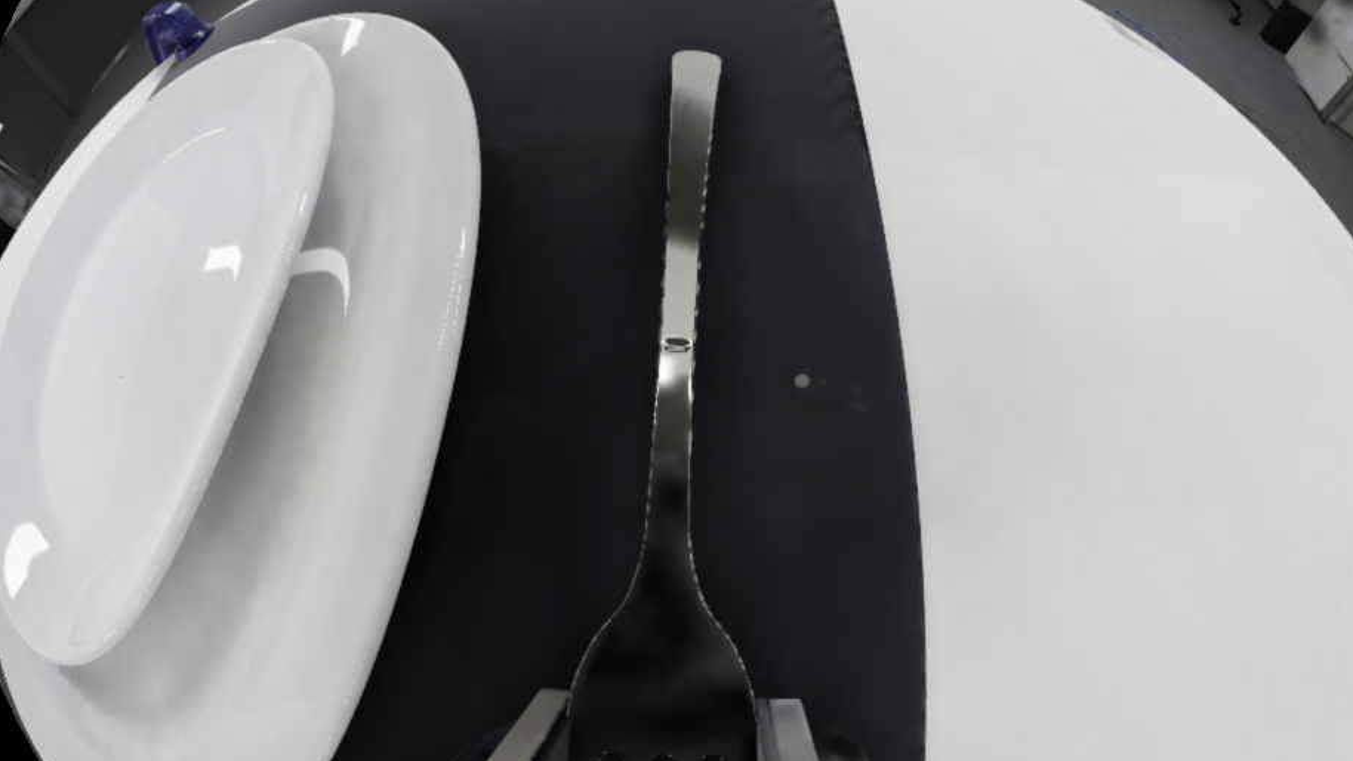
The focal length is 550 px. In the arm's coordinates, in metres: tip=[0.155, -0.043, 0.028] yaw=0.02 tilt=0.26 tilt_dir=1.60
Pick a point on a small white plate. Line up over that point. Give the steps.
Small white plate: pixel (237, 162)
Going straight down, the gripper lands at: (678, 733)
Error right in the picture ≈ -0.131 m
Error up in the picture ≈ 0.120 m
Picture right, in the arm's axes = (cos(yaw), sin(yaw)) = (cos(0.02), sin(0.02)) = (1.000, 0.020)
Picture up, in the arm's axes = (-sin(yaw), cos(yaw)) = (-0.020, 1.000)
Move = error right × picture right + error up × picture up = -0.131 × (1.000, 0.020) + 0.120 × (-0.020, 1.000) = (-0.133, 0.117) m
Goal = tip + move = (0.155, -0.043) + (-0.133, 0.117) = (0.022, 0.074) m
Length of the move = √((-0.133)² + 0.117²) = 0.177 m
Lined up already (within 0.02 m)? 0.177 ≥ 0.02, so no
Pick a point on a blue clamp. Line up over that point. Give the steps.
Blue clamp: pixel (205, 31)
Going straight down, the gripper lands at: (678, 733)
Error right in the picture ≈ -0.298 m
Error up in the picture ≈ 0.271 m
Picture right, in the arm's axes = (cos(yaw), sin(yaw)) = (cos(0.02), sin(0.02)) = (1.000, 0.020)
Picture up, in the arm's axes = (-sin(yaw), cos(yaw)) = (-0.020, 1.000)
Move = error right × picture right + error up × picture up = -0.298 × (1.000, 0.020) + 0.271 × (-0.020, 1.000) = (-0.303, 0.265) m
Goal = tip + move = (0.155, -0.043) + (-0.303, 0.265) = (-0.148, 0.222) m
Length of the move = √((-0.303)² + 0.265²) = 0.403 m
Lined up already (within 0.02 m)? 0.403 ≥ 0.02, so no
